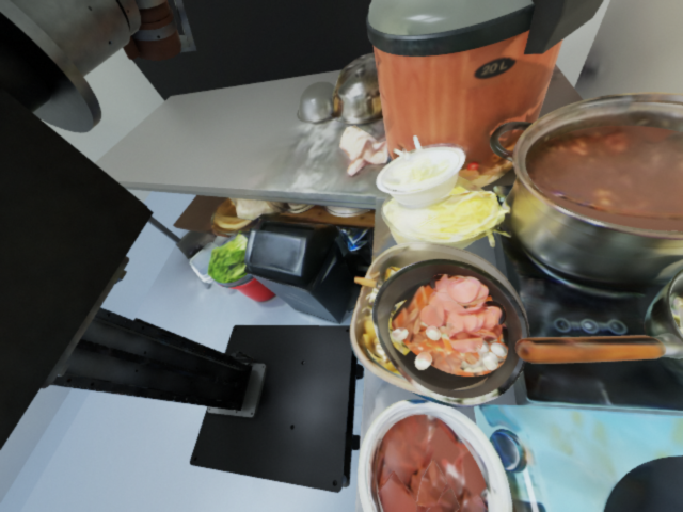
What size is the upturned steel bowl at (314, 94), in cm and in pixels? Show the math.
Actual size ~ 16.4 cm
Edge pixels: (314, 121), (317, 82)
Size in pixels = sqrt((317 - 314)**2 + (121 - 82)**2) = 39 px
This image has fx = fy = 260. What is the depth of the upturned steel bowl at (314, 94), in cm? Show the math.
Distance from the camera = focal length * actual size / size in pixels = 260 * 16.4 / 39 = 109.3 cm
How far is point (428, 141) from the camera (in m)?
0.569
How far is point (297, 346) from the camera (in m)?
0.989
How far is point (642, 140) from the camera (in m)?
0.396
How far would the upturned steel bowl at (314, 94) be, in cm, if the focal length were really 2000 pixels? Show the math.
Distance from the camera = focal length * actual size / size in pixels = 2000 * 16.4 / 39 = 841.0 cm
